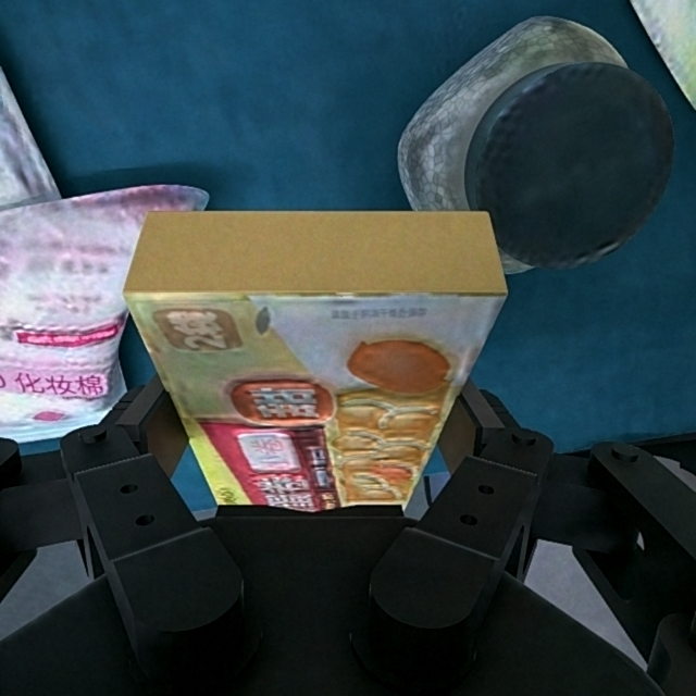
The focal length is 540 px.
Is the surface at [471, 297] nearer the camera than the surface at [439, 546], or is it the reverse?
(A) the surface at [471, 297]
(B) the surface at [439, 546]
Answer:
B
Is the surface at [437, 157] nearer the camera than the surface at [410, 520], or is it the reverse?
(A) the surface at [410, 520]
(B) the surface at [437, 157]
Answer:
A
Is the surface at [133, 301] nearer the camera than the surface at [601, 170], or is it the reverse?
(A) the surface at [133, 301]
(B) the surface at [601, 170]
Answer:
A
